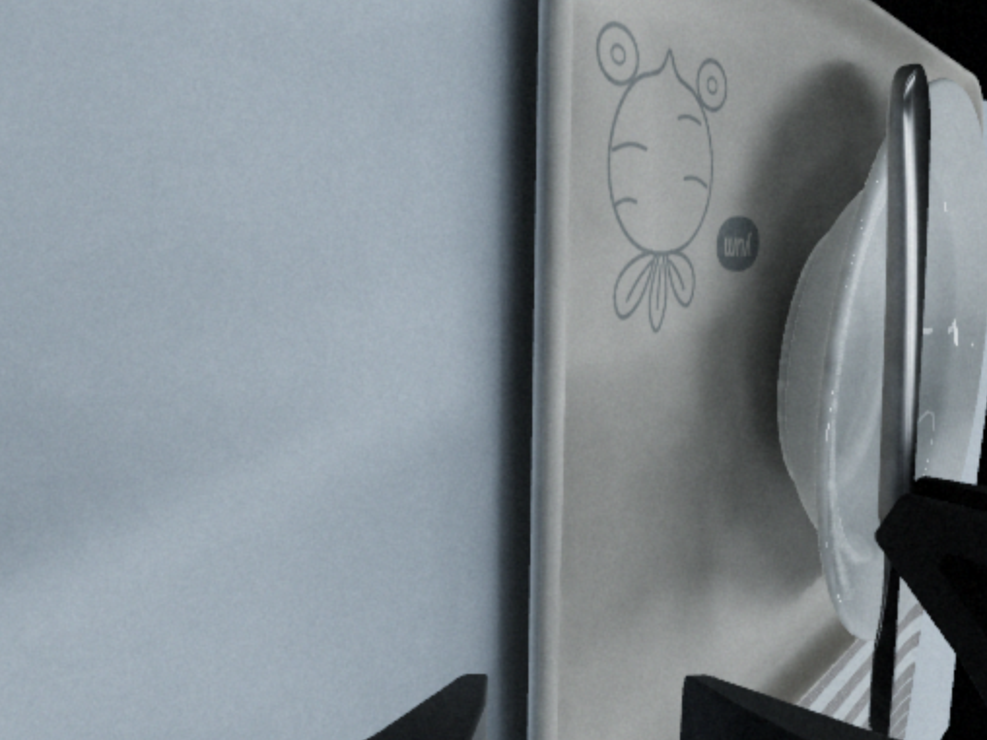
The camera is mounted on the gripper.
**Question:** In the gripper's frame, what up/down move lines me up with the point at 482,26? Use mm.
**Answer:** Up by 94 millimetres.

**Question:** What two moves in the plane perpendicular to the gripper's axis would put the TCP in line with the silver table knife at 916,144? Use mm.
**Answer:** Right by 75 millimetres, up by 70 millimetres.

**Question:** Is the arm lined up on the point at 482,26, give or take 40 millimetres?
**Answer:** No.

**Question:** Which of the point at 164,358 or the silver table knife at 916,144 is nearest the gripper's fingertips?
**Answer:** The point at 164,358.

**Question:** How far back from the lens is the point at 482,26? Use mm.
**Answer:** 174 millimetres.

